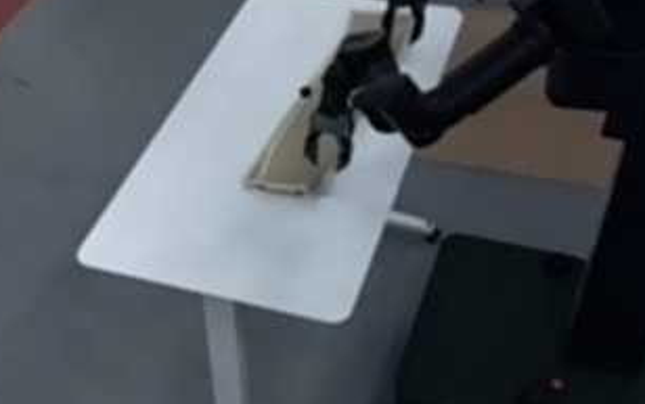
How far is the spot at column 442, row 312 from where the picture was taken? Use a full sentence.
The spot at column 442, row 312 appears at a camera distance of 2.52 m.

closer to camera: the spot at column 486, row 185 or the spot at column 308, row 229? Use a full sentence.
Of the spot at column 308, row 229 and the spot at column 486, row 185, the one nearer the lens is the spot at column 308, row 229.

closer to camera: the spot at column 74, row 178 or the spot at column 269, row 386? Use a full sentence.
In this photo, of the spot at column 74, row 178 and the spot at column 269, row 386, the one closer to the camera is the spot at column 269, row 386.

At what distance from the camera does the spot at column 252, row 45 appear? Use a full sentence.
The depth at the spot at column 252, row 45 is 2.62 m.

Estimate depth: the spot at column 241, row 55. Use a full sentence.
The depth of the spot at column 241, row 55 is 2.58 m.

How long would a straight line from the spot at column 308, row 229 to the spot at column 74, row 178 be? Use a full sentence.
Taking depth into account, the spot at column 308, row 229 and the spot at column 74, row 178 are 1.62 m apart.

